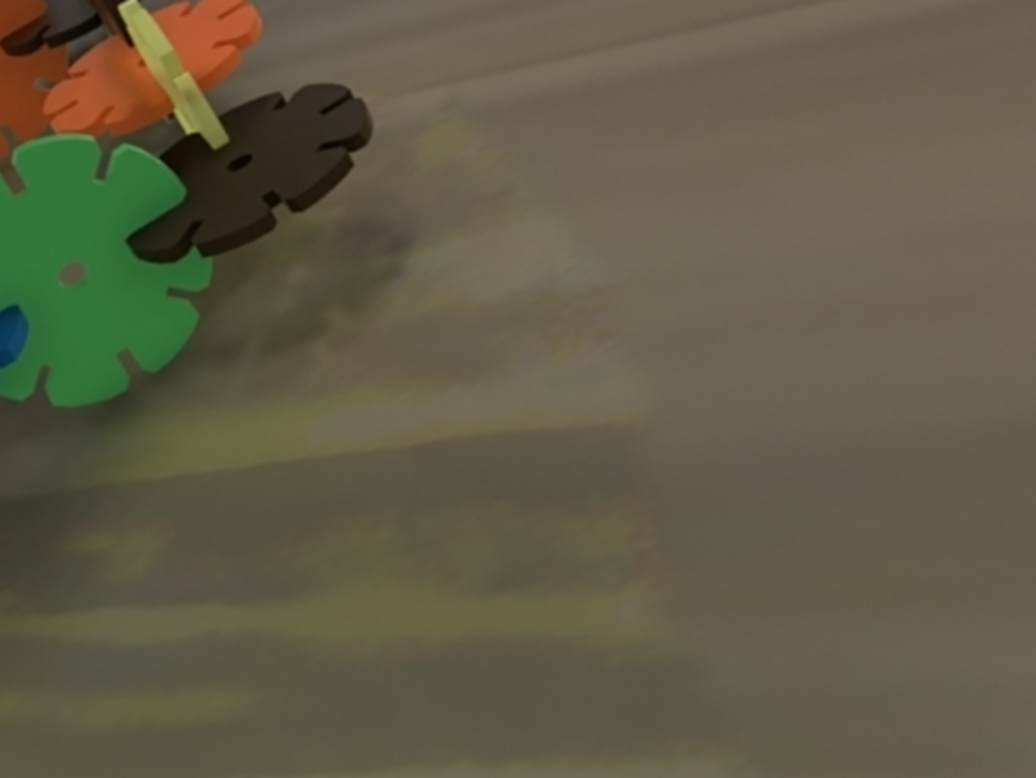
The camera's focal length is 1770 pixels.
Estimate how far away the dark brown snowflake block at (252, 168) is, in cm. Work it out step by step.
Physical size ≈ 3.2 cm
Opposite edges: (127, 244), (364, 101)
Size in the image = √((364 - 127)² + (244 - 101)²) = 277 px
Depth = focal length × physical size / size in the image = 1770 × 3.2 / 277 = 20.4 cm
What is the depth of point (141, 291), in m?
0.21
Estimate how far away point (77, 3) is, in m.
0.28
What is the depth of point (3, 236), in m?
0.20
